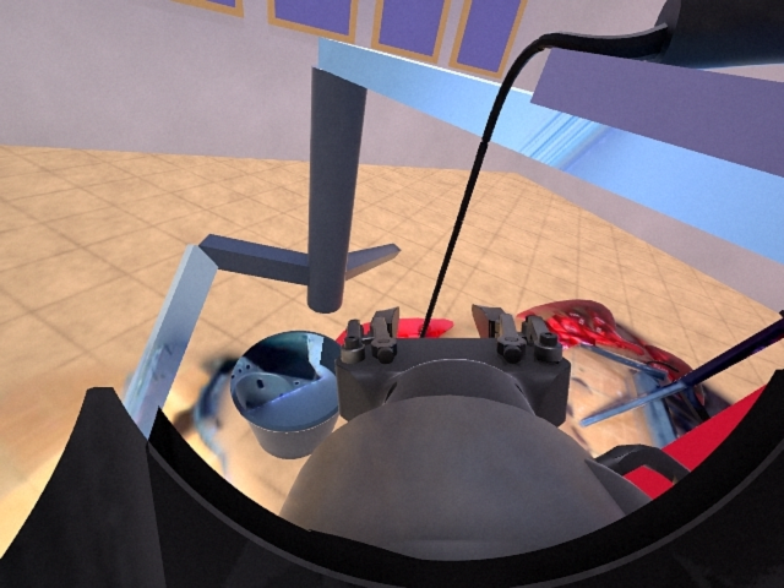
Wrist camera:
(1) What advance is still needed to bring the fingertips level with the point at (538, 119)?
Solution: 1.7 inches
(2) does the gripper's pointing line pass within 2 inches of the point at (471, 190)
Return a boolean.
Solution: false
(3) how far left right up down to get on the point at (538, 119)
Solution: right: 3.1 inches, up: 5.7 inches
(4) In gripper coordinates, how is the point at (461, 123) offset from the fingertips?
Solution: right: 1.0 inches, up: 6.3 inches, forward: 4.1 inches
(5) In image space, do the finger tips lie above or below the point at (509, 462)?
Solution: above
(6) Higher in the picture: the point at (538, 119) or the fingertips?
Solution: the point at (538, 119)
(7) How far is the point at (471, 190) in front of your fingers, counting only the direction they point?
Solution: 0.6 inches
